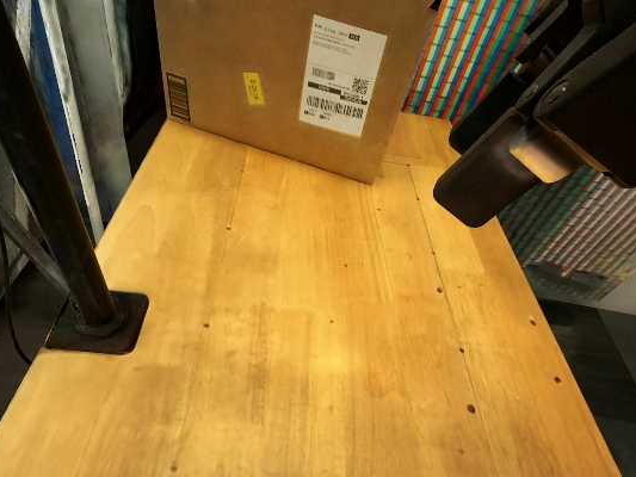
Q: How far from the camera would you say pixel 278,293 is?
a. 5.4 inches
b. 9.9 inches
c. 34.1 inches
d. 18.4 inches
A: d
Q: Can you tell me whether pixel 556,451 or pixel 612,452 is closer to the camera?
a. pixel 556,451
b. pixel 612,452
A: a
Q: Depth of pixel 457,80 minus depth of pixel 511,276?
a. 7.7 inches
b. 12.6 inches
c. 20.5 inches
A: c
